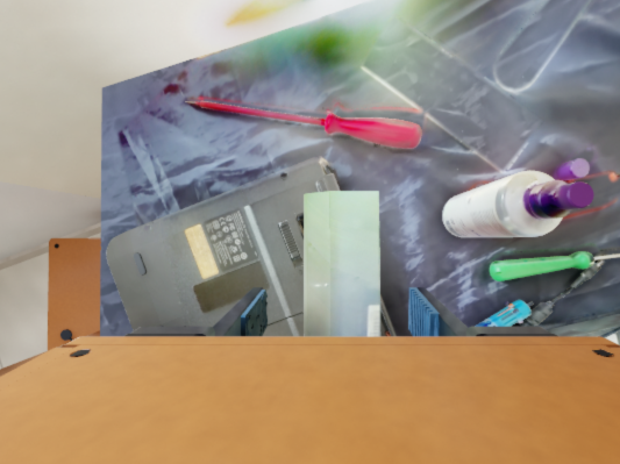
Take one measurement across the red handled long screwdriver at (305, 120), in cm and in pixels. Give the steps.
Actual size ≈ 25.2 cm
Edge pixels: (192, 104), (421, 137)
Apparent size = √((421 − 192)² + (137 − 104)²) = 231 px
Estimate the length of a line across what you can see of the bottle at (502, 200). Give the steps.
Actual size ≈ 4.5 cm
Edge pixels: (502, 179), (502, 237)
Apparent size = 237 − 179 = 58 px
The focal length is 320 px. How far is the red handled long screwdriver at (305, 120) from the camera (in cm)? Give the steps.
Distance = focal length × actual size ÷ apparent size = 320 × 25.2 ÷ 231 = 34.9 cm
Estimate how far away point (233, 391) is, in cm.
6.7
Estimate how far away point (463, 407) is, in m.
0.062
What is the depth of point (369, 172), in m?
0.353
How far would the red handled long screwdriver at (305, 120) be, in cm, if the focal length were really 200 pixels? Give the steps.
Distance = focal length × actual size ÷ apparent size = 200 × 25.2 ÷ 231 = 21.8 cm
